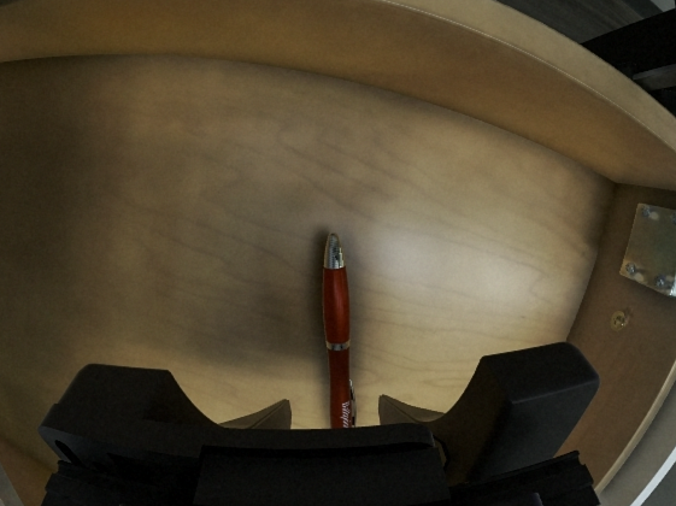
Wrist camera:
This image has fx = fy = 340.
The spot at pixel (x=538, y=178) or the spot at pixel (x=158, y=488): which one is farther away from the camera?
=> spot at pixel (x=538, y=178)
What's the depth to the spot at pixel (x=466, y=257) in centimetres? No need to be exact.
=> 17
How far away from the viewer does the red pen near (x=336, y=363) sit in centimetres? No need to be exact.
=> 17
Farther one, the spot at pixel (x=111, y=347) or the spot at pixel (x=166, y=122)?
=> spot at pixel (x=111, y=347)
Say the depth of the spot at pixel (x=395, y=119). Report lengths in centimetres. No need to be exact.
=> 15
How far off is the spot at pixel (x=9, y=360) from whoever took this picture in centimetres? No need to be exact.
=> 17
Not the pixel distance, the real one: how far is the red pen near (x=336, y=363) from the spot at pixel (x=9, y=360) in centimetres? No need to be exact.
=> 26
